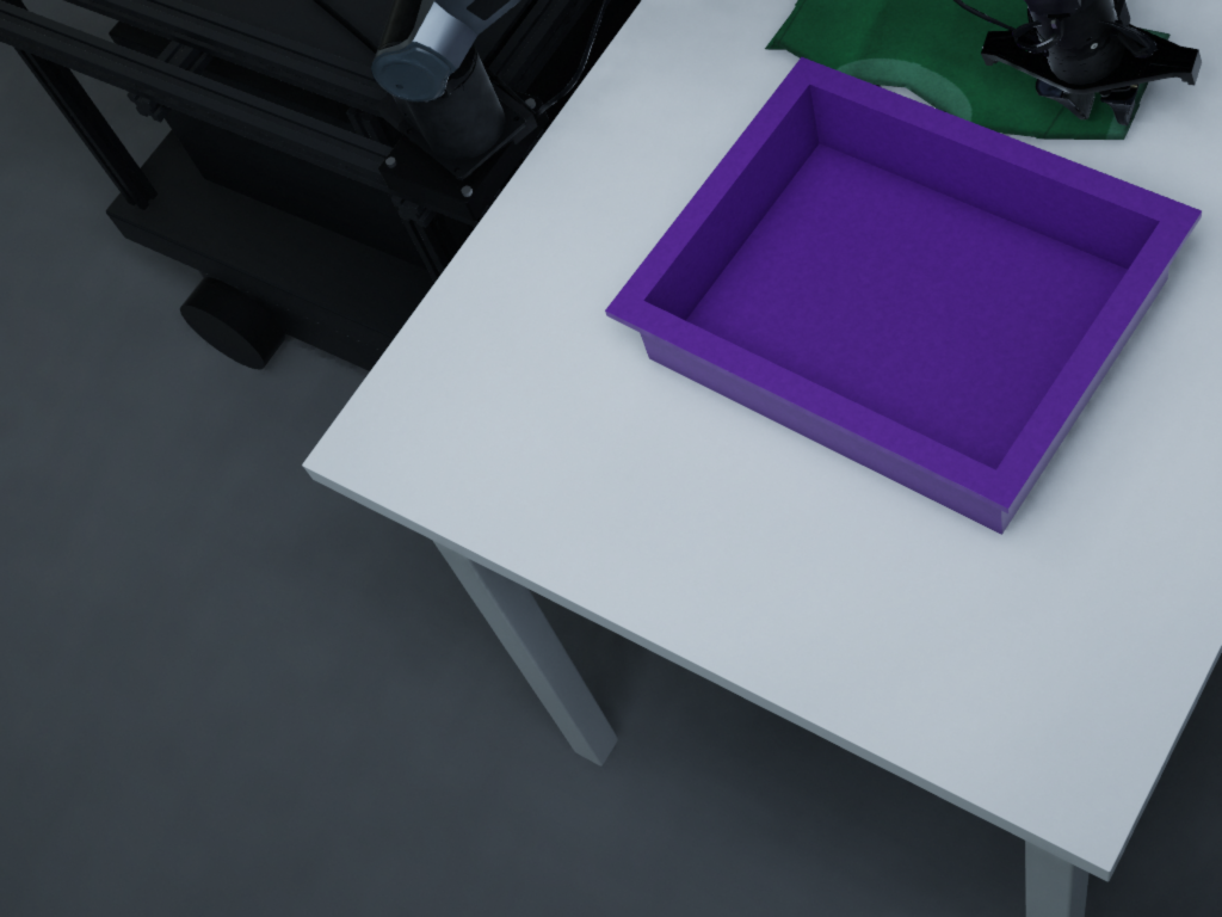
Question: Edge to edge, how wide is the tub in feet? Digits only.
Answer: 1.1

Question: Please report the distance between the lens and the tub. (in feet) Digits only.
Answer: 4.5

